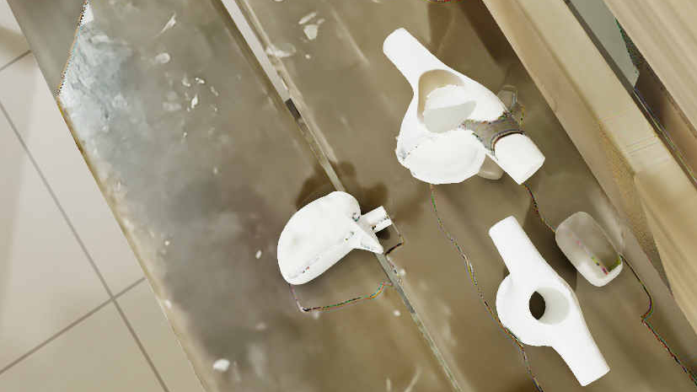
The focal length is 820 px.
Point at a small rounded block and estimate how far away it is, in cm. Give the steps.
Position in the image: (595, 269)
Endpoints: (565, 220), (613, 278)
Size in the image = √((613 - 565)² + (278 - 220)²) = 75 px
Physical size ≈ 6.6 cm
Distance from the camera = focal length × physical size / size in the image = 820 × 6.6 / 75 = 72.2 cm
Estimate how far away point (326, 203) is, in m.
0.740
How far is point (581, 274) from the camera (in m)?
0.732
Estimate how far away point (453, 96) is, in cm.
64.5
